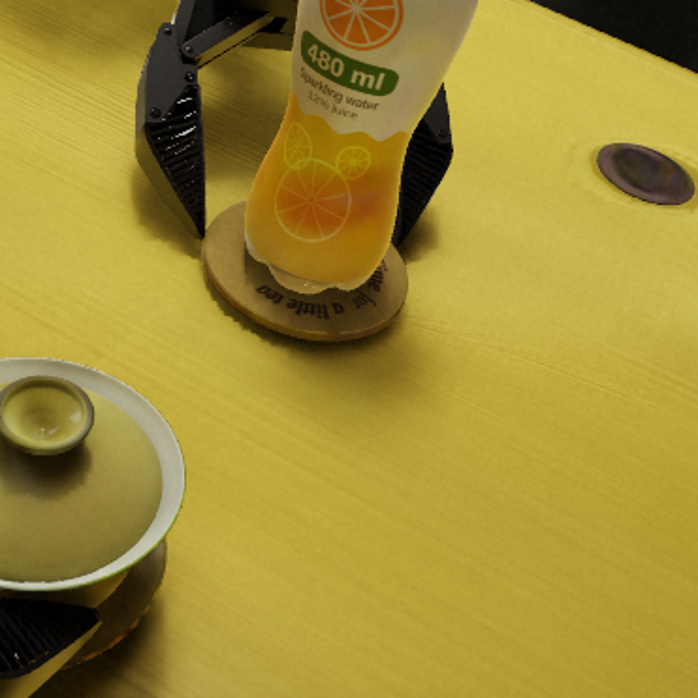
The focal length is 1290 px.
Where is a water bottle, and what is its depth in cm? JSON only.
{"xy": [371, 100], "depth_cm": 49.4}
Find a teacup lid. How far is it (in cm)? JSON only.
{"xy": [40, 482], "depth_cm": 37.6}
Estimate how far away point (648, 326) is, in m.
0.62
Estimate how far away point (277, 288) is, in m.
0.56
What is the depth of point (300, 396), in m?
0.53
